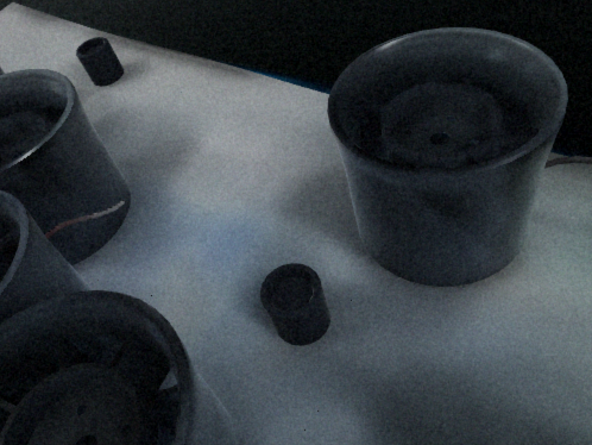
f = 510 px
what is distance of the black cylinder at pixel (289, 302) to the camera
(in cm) 14.0 centimeters
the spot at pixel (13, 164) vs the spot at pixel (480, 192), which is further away the spot at pixel (13, 164)
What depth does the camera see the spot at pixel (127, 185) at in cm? 20.4 centimeters
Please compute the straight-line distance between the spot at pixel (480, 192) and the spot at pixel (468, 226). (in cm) 1.4 centimeters
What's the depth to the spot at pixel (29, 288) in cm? 12.5 centimeters
